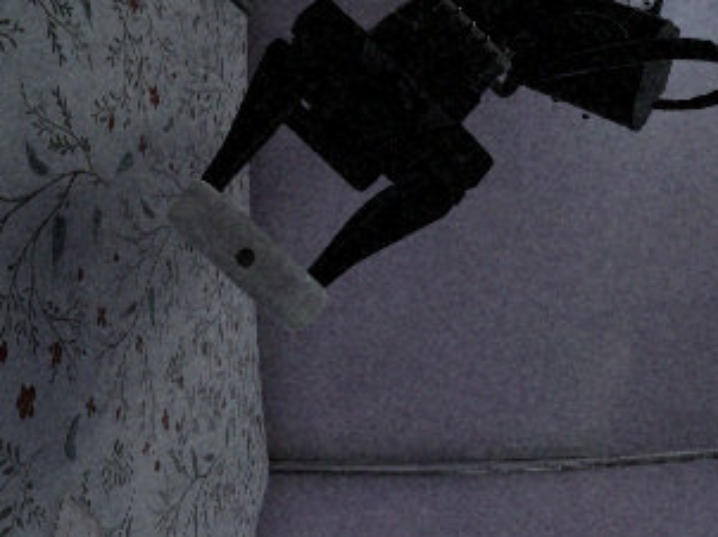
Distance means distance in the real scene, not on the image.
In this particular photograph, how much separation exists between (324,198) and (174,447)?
469 mm

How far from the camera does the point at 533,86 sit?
0.254 meters

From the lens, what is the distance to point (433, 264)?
83.7cm

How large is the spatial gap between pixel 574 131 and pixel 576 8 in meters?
0.616

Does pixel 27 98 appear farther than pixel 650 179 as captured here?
No

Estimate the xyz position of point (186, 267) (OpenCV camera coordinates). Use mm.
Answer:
(-152, -3, 482)

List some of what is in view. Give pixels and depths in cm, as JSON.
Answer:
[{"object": "white remote control", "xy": [208, 219], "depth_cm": 15.0}]

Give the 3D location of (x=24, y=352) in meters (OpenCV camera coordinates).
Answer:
(-0.154, 0.035, 0.226)

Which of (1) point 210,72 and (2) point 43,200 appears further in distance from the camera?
(1) point 210,72

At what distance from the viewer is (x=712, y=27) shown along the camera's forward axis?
2.426 feet

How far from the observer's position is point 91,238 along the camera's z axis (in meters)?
0.300

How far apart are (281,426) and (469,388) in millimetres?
318

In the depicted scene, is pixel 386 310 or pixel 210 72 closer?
pixel 210 72

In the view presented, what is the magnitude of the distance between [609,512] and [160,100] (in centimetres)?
85.5

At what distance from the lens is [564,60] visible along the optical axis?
0.494ft

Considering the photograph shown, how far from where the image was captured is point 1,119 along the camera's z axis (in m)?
0.206

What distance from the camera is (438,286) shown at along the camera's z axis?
0.845 m

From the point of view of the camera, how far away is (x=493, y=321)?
858mm
